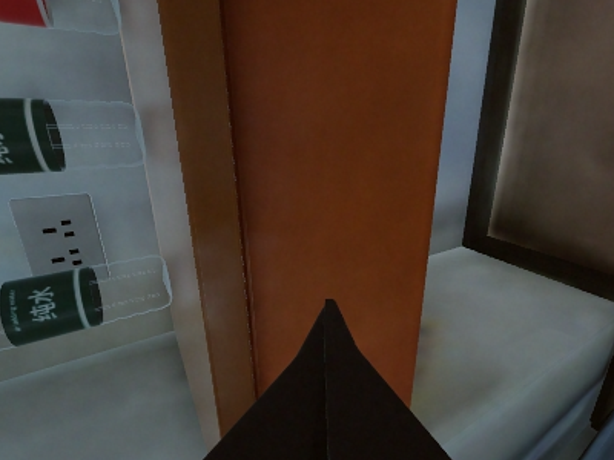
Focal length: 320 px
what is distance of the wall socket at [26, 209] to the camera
Around 397 millimetres.
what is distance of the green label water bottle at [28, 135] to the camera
Around 281 millimetres.
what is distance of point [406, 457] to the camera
Around 43 millimetres.
